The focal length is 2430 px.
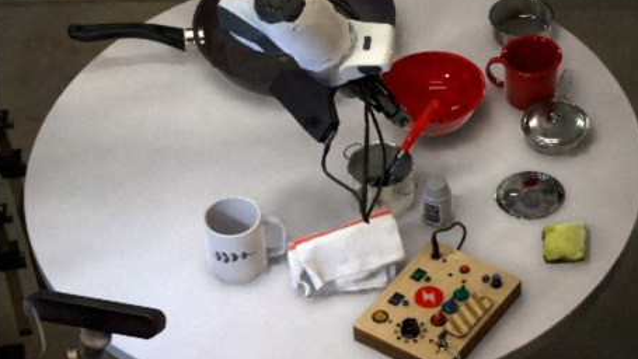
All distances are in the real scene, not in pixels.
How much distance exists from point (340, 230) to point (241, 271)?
15.1 cm

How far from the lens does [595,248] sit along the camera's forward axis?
11.157 ft

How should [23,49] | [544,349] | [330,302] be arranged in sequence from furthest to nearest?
[23,49] > [544,349] > [330,302]

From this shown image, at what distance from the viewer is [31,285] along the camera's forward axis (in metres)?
4.46

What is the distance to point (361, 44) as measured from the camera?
323.4 cm

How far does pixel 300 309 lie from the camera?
11.007ft

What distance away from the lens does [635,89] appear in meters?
4.73

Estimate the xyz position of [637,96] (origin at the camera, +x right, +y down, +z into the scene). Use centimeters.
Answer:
(61.8, -16.2, 471.7)

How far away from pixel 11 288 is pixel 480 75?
0.76m

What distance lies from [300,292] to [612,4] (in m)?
1.74

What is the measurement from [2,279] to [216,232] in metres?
1.15

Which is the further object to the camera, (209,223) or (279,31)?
(209,223)

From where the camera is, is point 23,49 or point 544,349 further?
point 23,49

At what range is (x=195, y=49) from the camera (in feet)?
12.37

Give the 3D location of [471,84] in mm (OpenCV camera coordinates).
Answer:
(228, -141, 3619)

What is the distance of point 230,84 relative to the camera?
370.4 cm

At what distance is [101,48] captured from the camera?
493.1 cm
